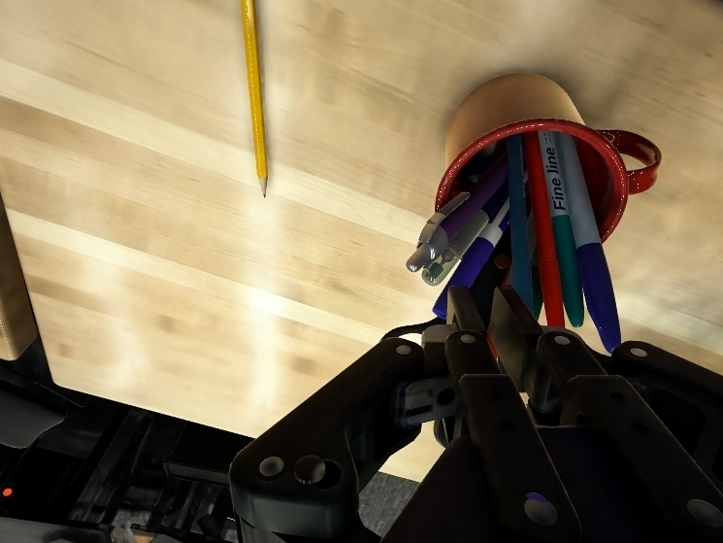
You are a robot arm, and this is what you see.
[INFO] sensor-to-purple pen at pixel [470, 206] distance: 21.7 cm
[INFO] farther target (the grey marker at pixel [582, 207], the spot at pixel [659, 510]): the grey marker at pixel [582, 207]
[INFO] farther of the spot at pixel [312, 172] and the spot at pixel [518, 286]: the spot at pixel [312, 172]
